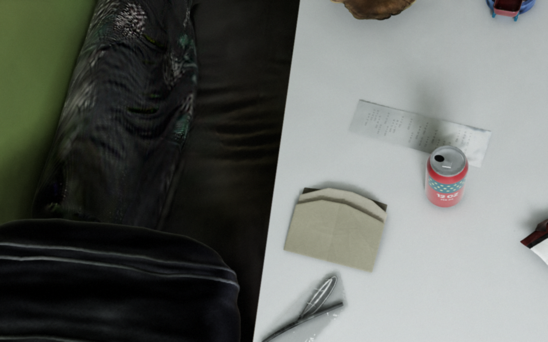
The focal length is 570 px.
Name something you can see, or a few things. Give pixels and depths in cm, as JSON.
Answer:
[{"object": "small clear bag", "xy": [310, 311], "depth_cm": 95.2}, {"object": "white paper strip", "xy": [376, 119], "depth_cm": 110.2}, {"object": "red soda can", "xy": [450, 186], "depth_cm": 90.9}]

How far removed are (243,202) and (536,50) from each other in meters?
0.693

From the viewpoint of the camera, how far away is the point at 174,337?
991 millimetres

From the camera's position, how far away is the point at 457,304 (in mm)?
916

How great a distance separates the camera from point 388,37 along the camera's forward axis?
118.7 cm

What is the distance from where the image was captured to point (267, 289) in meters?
0.994

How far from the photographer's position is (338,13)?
4.089ft

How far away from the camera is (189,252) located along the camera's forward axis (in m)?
1.071

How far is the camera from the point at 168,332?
3.247ft

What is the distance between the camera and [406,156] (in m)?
1.055

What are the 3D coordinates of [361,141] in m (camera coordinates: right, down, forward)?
(0.168, -0.056, 1.089)

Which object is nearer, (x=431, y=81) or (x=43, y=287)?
(x=43, y=287)

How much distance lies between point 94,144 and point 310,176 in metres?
0.514

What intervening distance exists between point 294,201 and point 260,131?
38.3cm

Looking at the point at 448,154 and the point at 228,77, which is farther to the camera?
the point at 228,77

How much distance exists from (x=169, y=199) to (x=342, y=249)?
53.5cm

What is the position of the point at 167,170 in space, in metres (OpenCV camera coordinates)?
(-0.259, -0.002, 1.384)
